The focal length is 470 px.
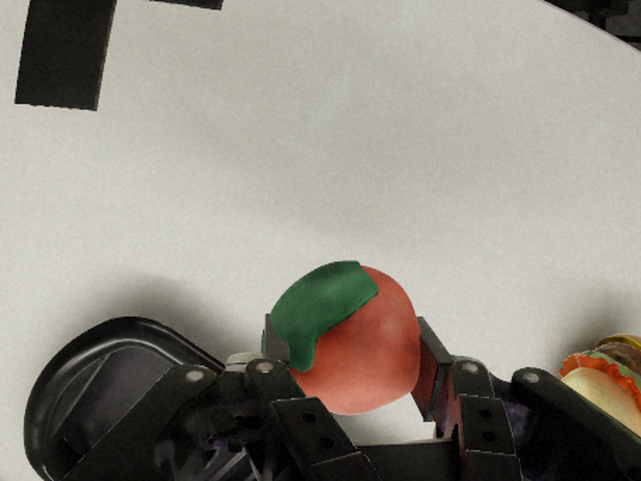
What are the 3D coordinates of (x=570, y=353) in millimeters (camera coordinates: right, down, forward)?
(162, 68, 271)

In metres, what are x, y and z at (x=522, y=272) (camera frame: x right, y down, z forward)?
(0.114, 0.016, 0.251)

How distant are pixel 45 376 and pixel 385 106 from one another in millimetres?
222

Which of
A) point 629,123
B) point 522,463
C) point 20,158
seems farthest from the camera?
point 629,123

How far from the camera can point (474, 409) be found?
10.1 cm

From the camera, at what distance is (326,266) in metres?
0.162

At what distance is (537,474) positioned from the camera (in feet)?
0.373

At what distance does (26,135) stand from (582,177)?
0.982 feet

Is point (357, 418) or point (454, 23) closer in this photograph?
point (454, 23)

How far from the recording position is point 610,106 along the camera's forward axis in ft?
0.748

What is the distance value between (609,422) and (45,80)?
10.45 inches

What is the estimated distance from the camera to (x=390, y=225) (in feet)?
0.777

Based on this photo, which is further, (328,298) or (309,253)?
(309,253)

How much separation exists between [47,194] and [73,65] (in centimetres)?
6.9

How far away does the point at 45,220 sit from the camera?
0.220 metres

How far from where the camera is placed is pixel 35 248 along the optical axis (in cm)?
22.3

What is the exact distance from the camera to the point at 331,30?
0.681 ft

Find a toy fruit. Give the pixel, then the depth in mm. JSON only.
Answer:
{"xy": [363, 326], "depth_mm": 137}
